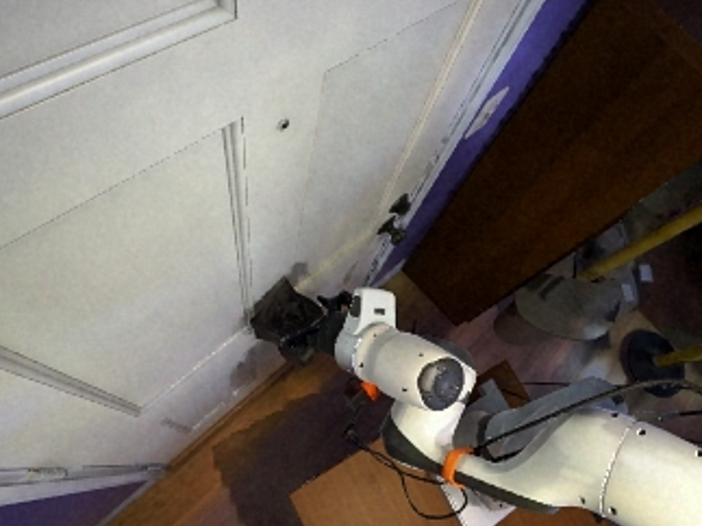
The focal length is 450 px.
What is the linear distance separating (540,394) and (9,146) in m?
2.196

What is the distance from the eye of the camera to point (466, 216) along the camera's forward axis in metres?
1.591

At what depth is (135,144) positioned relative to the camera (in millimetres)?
348

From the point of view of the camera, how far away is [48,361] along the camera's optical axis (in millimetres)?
522

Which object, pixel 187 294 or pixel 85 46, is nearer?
pixel 85 46

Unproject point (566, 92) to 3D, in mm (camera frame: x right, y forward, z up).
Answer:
(516, 1057, 401)

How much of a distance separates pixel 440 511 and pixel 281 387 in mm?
1000

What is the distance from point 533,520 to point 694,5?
3.809ft

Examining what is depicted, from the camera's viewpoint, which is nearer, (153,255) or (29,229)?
(29,229)

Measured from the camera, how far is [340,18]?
0.404 m

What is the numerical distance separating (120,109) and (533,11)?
2.116 ft

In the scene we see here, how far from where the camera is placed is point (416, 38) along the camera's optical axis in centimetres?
55.6

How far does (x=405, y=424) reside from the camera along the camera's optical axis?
1.977 ft

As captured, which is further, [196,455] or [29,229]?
[196,455]

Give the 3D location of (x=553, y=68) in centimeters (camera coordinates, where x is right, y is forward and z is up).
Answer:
(47.9, 105.0, 45.2)

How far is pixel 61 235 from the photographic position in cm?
38.4

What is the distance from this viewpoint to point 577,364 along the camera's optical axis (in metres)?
2.148
